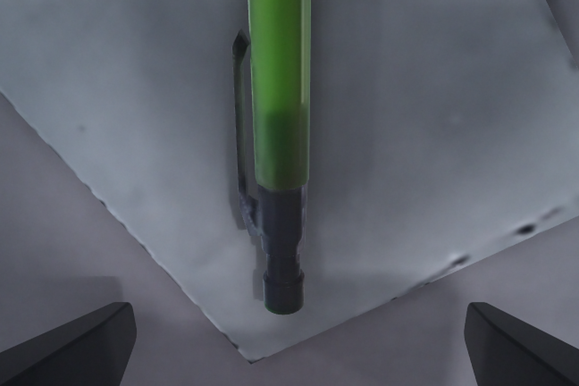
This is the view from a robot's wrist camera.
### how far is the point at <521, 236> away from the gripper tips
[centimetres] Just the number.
6.0

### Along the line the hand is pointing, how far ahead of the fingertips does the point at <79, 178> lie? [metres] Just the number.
0.016

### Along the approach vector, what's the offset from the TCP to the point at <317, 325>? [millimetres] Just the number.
16

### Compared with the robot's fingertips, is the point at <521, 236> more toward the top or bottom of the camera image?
top

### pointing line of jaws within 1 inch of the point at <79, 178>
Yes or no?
no

